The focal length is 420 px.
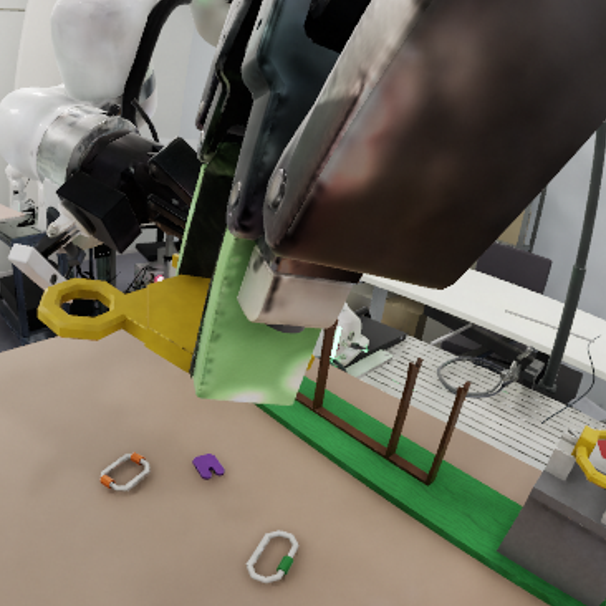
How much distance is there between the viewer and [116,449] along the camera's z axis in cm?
41.5

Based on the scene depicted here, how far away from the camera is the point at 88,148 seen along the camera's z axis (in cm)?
30.1

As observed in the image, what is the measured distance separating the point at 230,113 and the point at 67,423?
1.554ft

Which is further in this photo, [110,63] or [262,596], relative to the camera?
[110,63]

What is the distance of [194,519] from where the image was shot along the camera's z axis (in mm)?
342

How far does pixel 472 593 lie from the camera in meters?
0.282

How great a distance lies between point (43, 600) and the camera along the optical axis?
0.739 feet

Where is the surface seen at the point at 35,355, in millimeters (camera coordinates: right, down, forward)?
(-431, 70, 582)

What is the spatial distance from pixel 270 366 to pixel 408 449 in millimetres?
430

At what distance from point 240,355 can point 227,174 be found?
53 mm

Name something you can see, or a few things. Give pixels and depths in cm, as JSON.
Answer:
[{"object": "stand", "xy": [586, 538], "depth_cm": 25.3}]

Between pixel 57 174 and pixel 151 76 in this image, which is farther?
pixel 151 76

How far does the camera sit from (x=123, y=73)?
1.117 feet

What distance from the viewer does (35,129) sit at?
1.001ft

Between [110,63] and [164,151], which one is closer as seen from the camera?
[164,151]

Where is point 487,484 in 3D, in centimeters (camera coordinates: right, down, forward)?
(21.7, 20.8, 42.7)

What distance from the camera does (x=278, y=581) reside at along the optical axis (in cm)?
28.8

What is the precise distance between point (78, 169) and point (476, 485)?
1.647 ft
